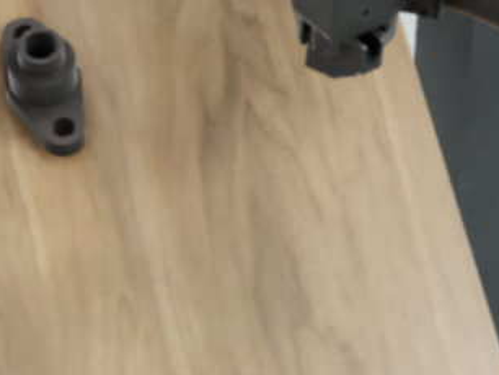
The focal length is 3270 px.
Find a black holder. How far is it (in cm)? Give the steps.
Location: (41, 87)
Edge pixels: (6, 90), (81, 83)
Size in pixels = sqrt((81 - 6)^2 + (90 - 83)^2) = 75 px
Physical size: about 4.8 cm
Distance from the camera = focal length * physical size / size in pixels = 3270 * 4.8 / 75 = 209.3 cm
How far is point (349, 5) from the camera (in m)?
1.68
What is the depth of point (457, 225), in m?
2.07
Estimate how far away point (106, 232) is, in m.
2.07
